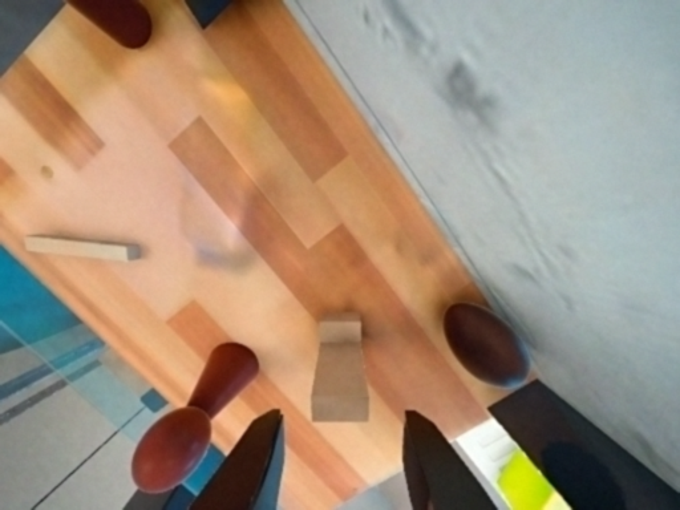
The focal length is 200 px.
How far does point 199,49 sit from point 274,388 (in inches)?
9.19

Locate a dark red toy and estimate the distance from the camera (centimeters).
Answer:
(178, 438), 9.2 centimeters

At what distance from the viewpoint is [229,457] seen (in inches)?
2.54

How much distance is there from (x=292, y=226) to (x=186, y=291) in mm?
92

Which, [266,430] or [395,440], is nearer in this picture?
[266,430]

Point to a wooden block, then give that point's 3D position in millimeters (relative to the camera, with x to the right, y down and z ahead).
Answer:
[343, 364], at (2, 63, 115)

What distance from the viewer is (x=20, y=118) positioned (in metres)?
0.126

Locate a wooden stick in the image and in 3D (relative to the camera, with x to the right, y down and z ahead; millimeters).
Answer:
(48,242), at (-188, -8, 130)

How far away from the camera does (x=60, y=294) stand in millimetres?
146

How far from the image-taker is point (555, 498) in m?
0.141

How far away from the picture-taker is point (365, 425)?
0.166 m

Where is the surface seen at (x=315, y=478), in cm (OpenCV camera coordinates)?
(-2.2, 19.6, 17.6)

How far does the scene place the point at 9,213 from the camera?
136 mm

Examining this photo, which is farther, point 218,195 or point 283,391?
point 283,391

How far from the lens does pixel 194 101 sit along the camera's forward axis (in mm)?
124

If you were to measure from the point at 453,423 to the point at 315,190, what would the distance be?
0.214m

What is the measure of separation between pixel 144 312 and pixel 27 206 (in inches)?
3.97

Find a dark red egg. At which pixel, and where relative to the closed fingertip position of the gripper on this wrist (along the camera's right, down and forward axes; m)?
(469, 344), offset (0.074, -0.020, 0.031)

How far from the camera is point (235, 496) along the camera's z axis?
0.054m

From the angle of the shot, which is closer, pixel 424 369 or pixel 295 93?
pixel 295 93

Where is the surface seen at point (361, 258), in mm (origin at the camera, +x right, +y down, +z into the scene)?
(15, 2, 141)
